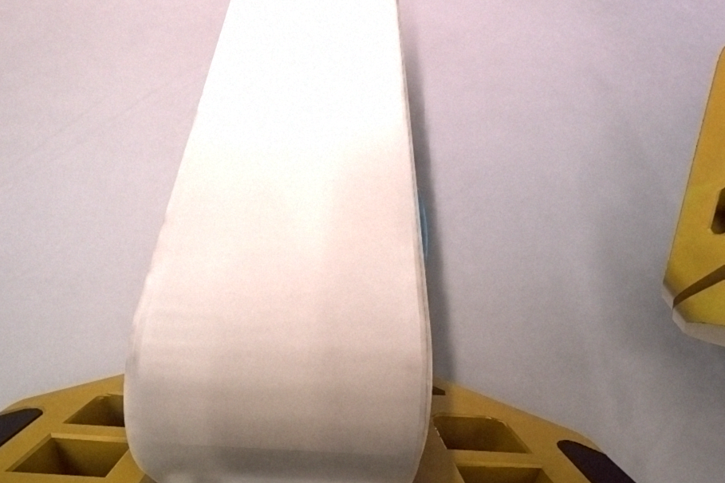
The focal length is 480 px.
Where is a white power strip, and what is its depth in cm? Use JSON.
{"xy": [236, 374], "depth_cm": 4.1}
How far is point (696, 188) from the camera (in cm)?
7.0
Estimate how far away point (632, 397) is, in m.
0.117
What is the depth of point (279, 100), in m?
0.061
